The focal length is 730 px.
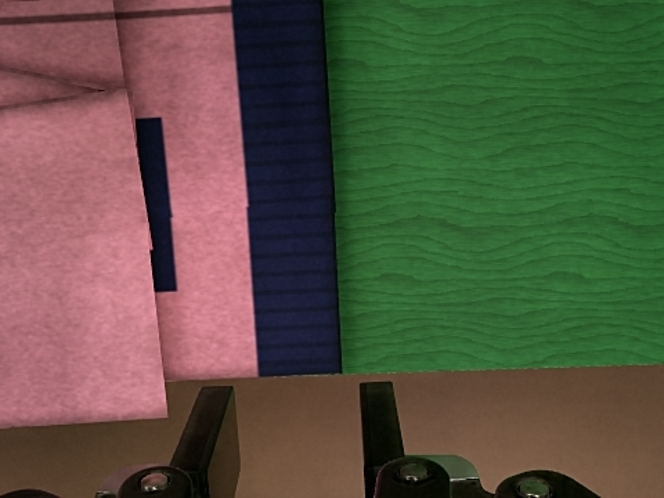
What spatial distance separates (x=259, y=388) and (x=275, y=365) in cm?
9.4

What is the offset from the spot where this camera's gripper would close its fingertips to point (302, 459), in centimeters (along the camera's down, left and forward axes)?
(6.9, 0.9, 21.3)

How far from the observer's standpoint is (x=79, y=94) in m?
0.251

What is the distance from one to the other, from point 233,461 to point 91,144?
14.4cm

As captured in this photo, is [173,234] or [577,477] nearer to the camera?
[173,234]

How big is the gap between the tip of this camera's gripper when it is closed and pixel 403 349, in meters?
0.126

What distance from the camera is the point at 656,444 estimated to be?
37.3cm

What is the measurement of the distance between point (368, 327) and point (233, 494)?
0.452 ft

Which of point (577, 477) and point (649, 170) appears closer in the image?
point (649, 170)

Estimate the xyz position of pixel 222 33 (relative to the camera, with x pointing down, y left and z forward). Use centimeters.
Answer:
(-7.6, 3.9, 26.1)

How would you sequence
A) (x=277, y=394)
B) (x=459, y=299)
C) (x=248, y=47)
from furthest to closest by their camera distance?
(x=277, y=394)
(x=459, y=299)
(x=248, y=47)

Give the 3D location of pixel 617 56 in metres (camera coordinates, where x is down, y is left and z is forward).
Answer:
(-0.070, -0.104, 0.267)

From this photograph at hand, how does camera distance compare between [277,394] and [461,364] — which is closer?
[461,364]

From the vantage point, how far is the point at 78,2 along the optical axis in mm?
249

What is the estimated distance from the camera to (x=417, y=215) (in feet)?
0.908

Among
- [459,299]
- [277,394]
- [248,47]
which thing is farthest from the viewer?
[277,394]

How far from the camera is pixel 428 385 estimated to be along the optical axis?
1.213 ft

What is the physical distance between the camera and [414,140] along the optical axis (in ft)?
0.894

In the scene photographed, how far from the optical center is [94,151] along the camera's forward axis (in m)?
0.256

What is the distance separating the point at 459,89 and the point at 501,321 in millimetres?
90

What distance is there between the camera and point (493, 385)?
369 mm

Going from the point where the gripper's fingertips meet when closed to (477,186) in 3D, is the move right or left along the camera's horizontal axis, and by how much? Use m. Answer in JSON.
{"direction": "right", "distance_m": 0.061}

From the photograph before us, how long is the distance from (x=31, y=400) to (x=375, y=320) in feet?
0.438

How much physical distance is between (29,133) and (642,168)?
22.1cm

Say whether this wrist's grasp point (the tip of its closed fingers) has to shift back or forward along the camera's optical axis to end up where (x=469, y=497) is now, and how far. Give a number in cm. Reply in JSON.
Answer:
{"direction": "back", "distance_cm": 4.5}

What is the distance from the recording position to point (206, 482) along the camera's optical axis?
125 millimetres

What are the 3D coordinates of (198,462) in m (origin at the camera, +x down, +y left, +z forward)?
(0.037, 0.023, 0.128)
